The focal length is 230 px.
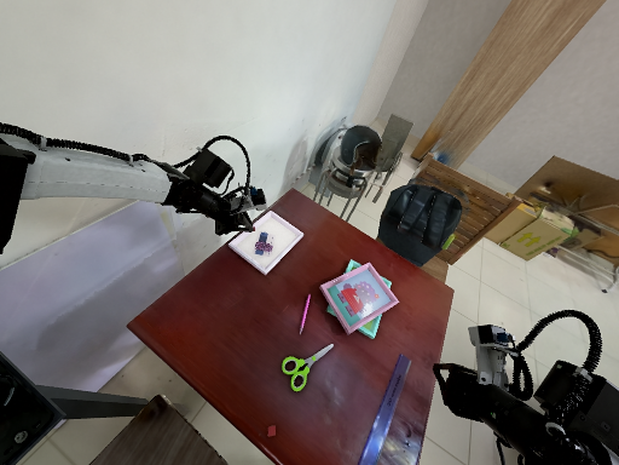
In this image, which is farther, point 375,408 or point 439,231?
point 439,231

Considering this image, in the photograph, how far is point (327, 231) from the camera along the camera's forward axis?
2.555 feet

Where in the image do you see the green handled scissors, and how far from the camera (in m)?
[325, 350], 0.548 m

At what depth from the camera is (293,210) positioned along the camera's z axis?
0.804 metres

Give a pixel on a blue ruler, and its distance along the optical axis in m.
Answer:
[379,435], 0.477 m

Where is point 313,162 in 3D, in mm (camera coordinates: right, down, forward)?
(35, -579, 1937)

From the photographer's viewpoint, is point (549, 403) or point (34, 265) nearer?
point (549, 403)

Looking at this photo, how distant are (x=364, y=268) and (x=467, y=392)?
371 millimetres

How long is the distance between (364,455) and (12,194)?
2.159 feet

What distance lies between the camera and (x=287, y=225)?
743 millimetres

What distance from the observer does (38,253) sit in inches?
20.28

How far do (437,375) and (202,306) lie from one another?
0.516 m

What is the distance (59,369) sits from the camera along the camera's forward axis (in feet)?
2.452

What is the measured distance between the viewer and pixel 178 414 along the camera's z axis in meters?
0.678

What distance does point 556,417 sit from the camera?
9.31 inches

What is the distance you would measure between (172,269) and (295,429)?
0.765 meters

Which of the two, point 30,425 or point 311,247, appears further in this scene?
point 311,247

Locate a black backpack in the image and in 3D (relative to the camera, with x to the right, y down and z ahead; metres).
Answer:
(418, 239), at (0.533, 0.032, 1.133)

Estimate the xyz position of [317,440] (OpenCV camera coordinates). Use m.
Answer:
(0.015, 0.404, 0.453)

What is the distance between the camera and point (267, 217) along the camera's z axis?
0.747 meters
